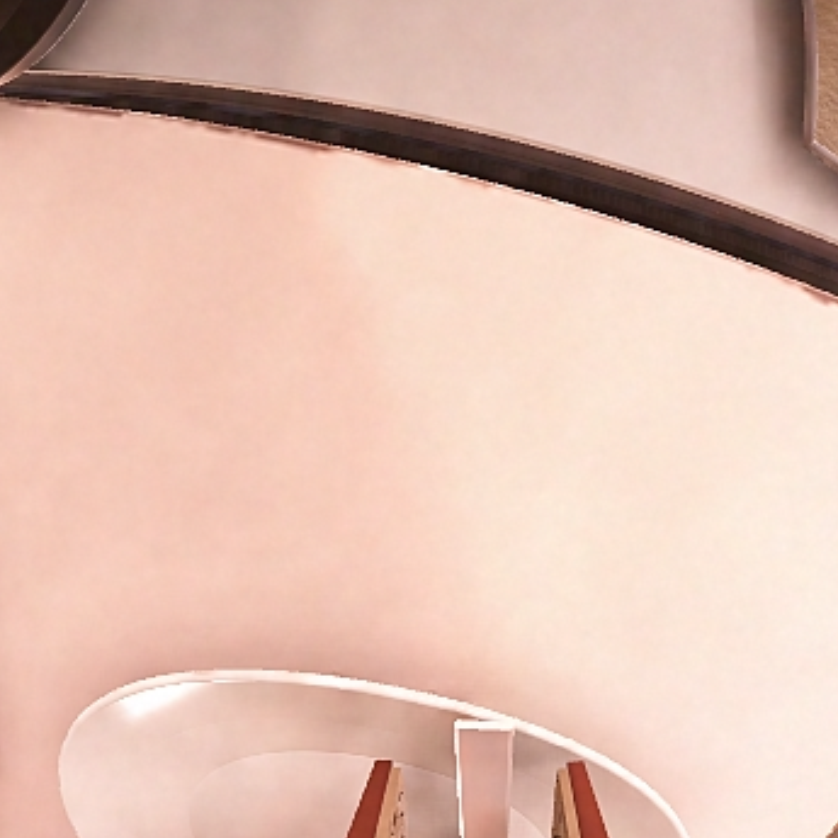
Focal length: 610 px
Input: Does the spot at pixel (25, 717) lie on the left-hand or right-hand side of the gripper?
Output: Left
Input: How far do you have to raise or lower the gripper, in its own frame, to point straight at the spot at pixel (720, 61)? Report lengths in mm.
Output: 154mm up
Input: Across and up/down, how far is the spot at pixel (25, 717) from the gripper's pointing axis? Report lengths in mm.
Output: 154mm left / 26mm down
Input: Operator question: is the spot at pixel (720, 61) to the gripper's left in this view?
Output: No
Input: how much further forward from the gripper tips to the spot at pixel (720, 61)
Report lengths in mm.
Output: 7mm
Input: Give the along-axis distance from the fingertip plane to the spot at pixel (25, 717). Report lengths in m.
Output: 0.032m
